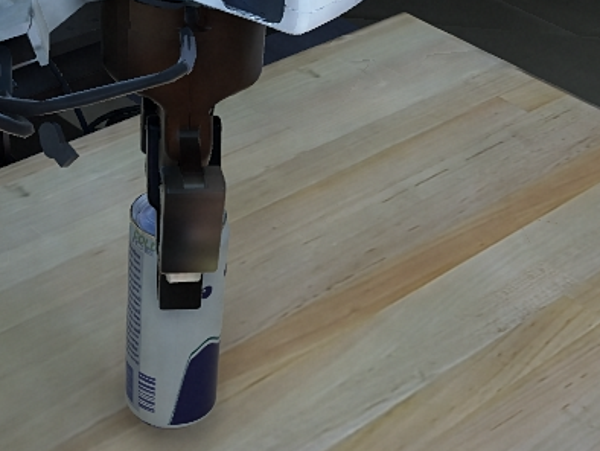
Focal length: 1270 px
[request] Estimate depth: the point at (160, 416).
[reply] 703 millimetres
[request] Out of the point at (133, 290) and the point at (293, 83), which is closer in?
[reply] the point at (133, 290)
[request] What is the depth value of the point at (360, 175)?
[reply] 961 millimetres
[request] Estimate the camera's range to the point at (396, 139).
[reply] 1009 millimetres
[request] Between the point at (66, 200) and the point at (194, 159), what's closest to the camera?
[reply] the point at (194, 159)
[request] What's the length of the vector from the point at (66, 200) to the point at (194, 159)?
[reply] 353 millimetres
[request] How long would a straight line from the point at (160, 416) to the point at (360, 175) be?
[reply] 320 millimetres
